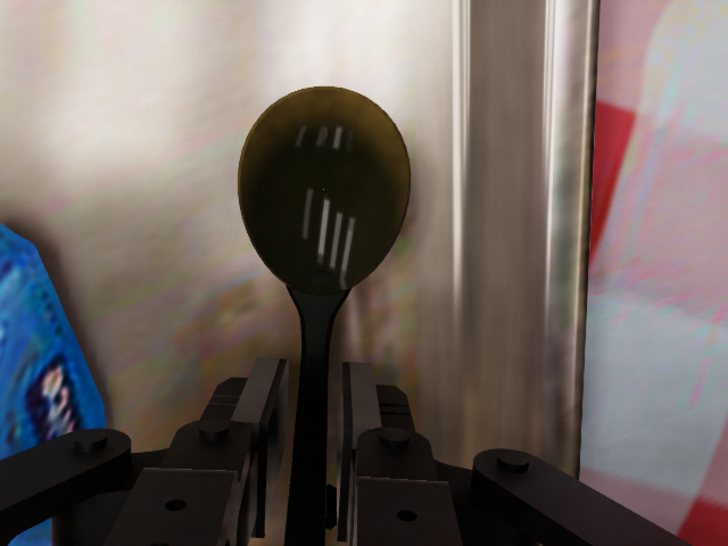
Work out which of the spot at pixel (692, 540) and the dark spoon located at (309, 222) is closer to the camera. the dark spoon located at (309, 222)
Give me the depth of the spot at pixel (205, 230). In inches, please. 6.2 inches
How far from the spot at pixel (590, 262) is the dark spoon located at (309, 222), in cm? 6.4 centimeters
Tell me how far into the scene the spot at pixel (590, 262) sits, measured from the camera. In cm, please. 16.3 centimeters
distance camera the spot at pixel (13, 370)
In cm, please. 14.7 centimeters
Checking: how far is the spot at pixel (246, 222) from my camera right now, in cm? 14.6 centimeters
